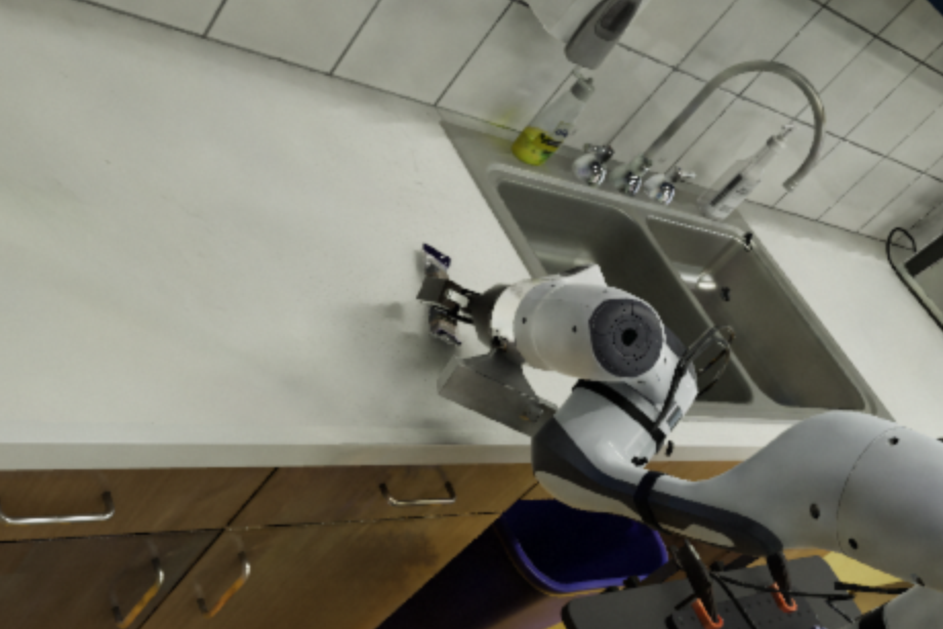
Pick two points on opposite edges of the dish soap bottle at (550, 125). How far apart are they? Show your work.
Actual size ~ 12.8 cm
Endpoints: (521, 161), (575, 97)
Size in pixels = sqrt((575 - 521)**2 + (161 - 97)**2) = 84 px
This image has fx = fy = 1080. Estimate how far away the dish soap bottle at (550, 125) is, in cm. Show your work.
Depth = focal length * actual size / size in pixels = 1080 * 12.8 / 84 = 164.6 cm
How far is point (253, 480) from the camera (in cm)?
107.2
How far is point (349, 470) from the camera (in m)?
1.141
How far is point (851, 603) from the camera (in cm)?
153.7
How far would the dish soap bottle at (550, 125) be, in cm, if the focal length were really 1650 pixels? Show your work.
Depth = focal length * actual size / size in pixels = 1650 * 12.8 / 84 = 251.4 cm
